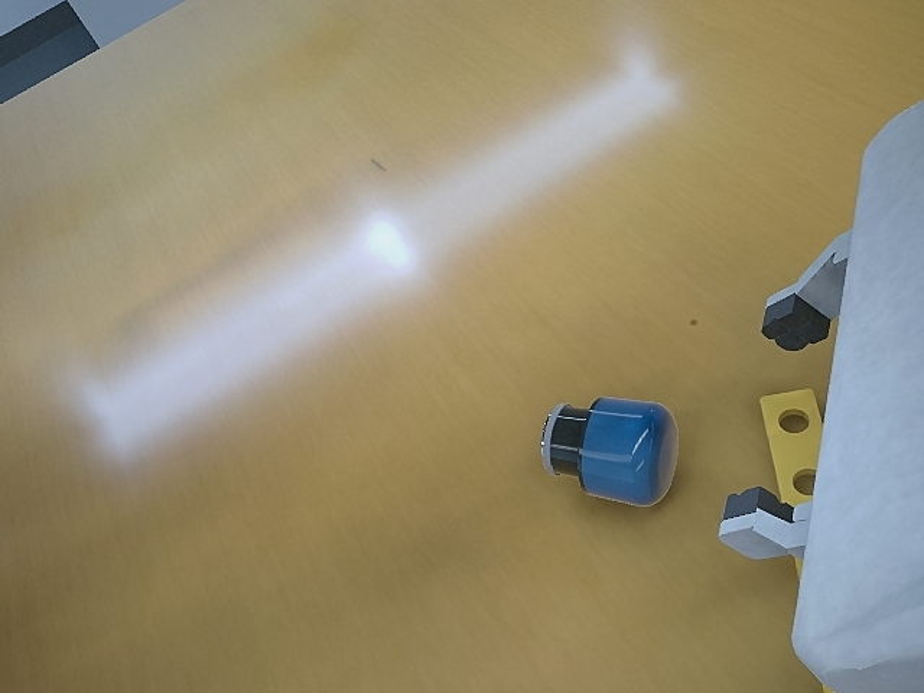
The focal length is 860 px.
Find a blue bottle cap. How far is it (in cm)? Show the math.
Location: (628, 449)
Edge pixels: (541, 442), (676, 457)
Apparent size = √((676 − 541)² + (457 − 442)²) = 136 px
Actual size ≈ 5.6 cm
Depth = focal length × actual size ÷ apparent size = 860 × 5.6 ÷ 136 = 35.4 cm
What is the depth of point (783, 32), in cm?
54.3
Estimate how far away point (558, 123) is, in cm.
55.7
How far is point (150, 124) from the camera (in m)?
0.735
